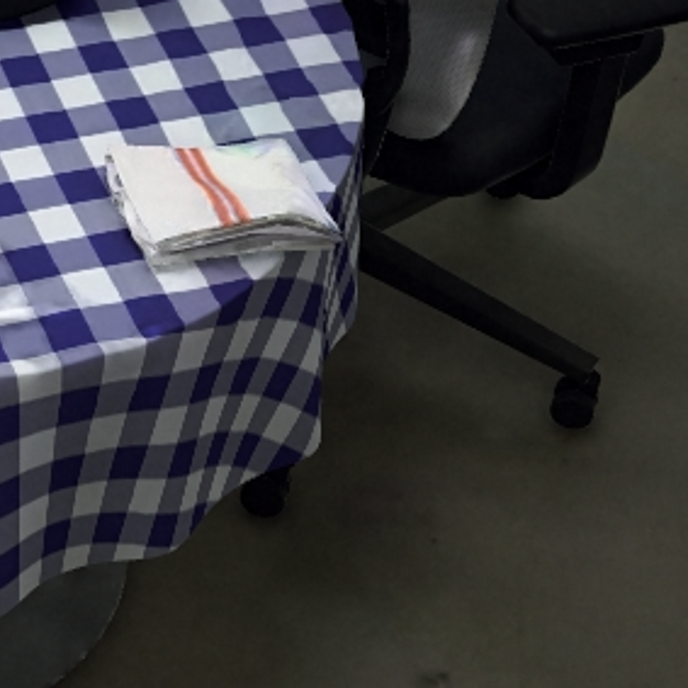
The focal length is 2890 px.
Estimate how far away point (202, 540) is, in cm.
339.0
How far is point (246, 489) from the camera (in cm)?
339.0
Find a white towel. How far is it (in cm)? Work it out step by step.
Pixel: (285, 210)
Edges: (117, 206), (313, 187)
Span in the image = sqrt((313 - 117)**2 + (206 - 187)**2) = 197 px
Actual span ~ 18.4 cm
Distance = focal length * actual span / span in the image = 2890 * 18.4 / 197 = 269.9 cm
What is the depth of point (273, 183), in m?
2.65
